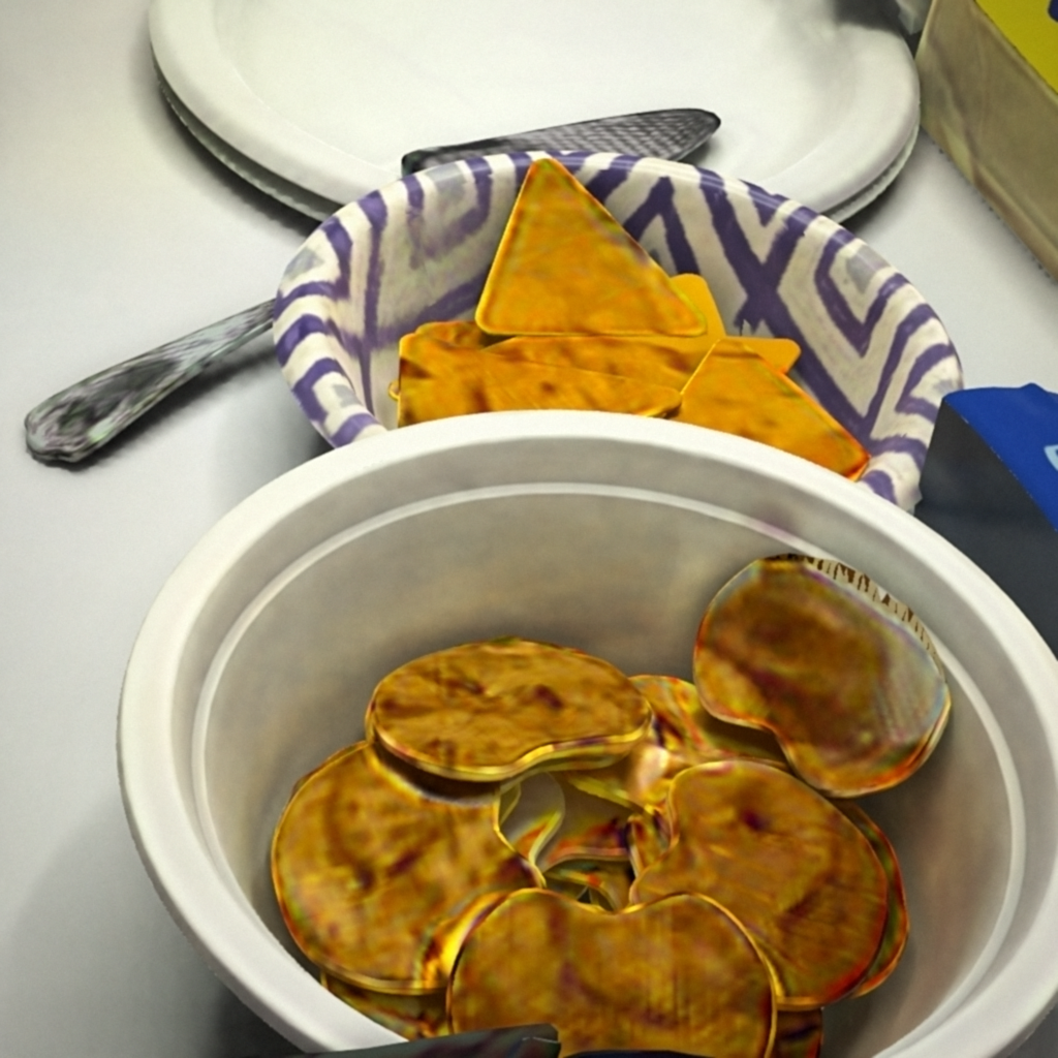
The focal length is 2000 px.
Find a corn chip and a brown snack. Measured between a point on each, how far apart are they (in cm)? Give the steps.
Corn chip: pixel (584, 256), depth: about 47.1 cm
Brown snack: pixel (853, 682), depth: about 35.3 cm
Difference in the image plane: about 10.1 cm
Depth difference = 47.1 - 35.3 = 11.8 cm
Total distance = sqrt(difference in the image plane^2 + depth difference^2) = sqrt(10.1^2 + 11.8^2) = 15.5 cm
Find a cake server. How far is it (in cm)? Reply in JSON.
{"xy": [82, 403], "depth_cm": 44.5}
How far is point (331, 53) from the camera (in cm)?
58.4
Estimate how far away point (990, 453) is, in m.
0.38
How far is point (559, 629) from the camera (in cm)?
38.5
